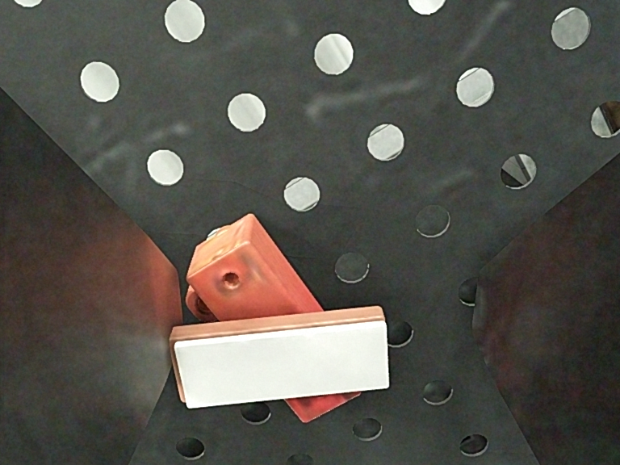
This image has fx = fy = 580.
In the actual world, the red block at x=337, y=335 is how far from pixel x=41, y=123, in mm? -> ~56 millimetres
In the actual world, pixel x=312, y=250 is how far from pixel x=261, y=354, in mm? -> ~22 millimetres
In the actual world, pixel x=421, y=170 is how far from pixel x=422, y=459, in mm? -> ~62 millimetres
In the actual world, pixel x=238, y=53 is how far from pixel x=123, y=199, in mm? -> ~30 millimetres
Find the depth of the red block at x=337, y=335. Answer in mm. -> ~84 millimetres
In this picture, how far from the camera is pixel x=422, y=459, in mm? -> ~119 millimetres
